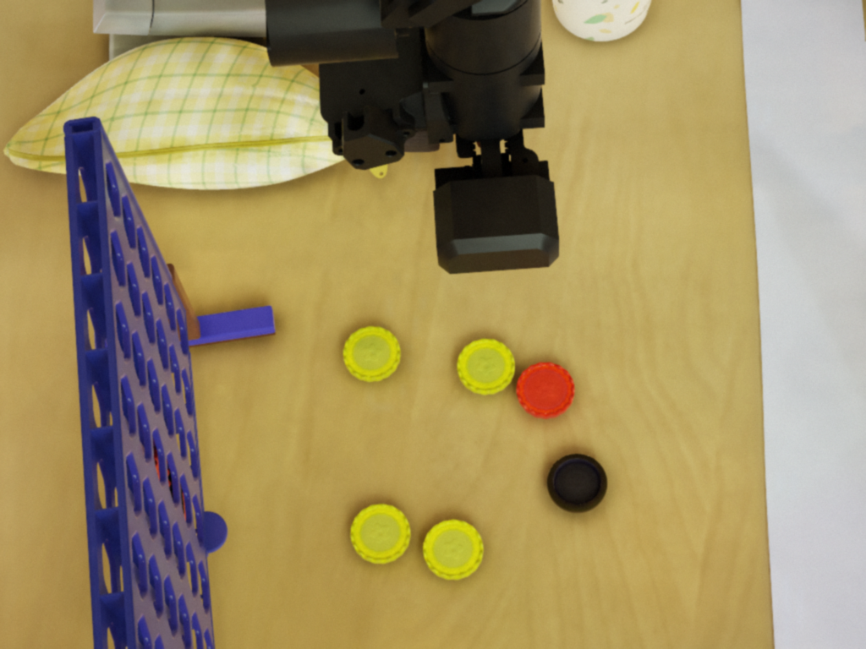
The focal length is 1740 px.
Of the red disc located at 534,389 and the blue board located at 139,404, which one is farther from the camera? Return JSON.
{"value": "red disc"}

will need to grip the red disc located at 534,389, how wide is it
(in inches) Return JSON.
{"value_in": 1.2}

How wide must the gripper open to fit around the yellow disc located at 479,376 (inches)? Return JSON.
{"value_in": 1.3}

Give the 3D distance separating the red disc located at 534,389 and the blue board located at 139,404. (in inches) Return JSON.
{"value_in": 10.5}

